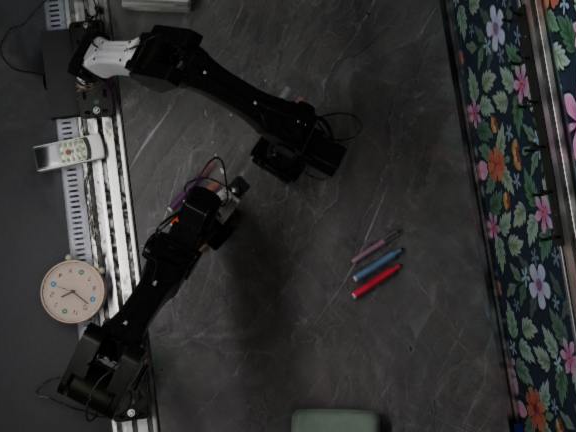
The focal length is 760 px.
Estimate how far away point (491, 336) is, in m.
1.599
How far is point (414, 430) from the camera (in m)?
1.564
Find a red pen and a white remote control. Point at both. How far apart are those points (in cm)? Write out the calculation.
Red pen: pixel (371, 285), depth ≈ 157.4 cm
White remote control: pixel (54, 150), depth ≈ 153.9 cm
Offset across the image ≈ 69.8 cm
Depth offset = 157.4 - 153.9 = 3.5 cm
Distance = √(offset across the image² + depth offset²) = √(69.8² + 3.5²) = 69.9 cm
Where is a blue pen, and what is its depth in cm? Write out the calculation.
Position in the image: (358, 276)
Edge pixels: (354, 279), (403, 248)
Apparent size = √((403 - 354)² + (279 - 248)²) = 58 px
Real size ≈ 12.5 cm
Distance = focal length · real size / apparent size = 760 · 12.5 / 58 = 163.8 cm
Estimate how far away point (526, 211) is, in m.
1.454
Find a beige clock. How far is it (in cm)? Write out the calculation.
Position in the image: (67, 302)
Edge pixels: (43, 279), (104, 303)
Apparent size = √((104 - 43)² + (303 - 279)²) = 66 px
Real size ≈ 12.7 cm
Distance = focal length · real size / apparent size = 760 · 12.7 / 66 = 146.2 cm
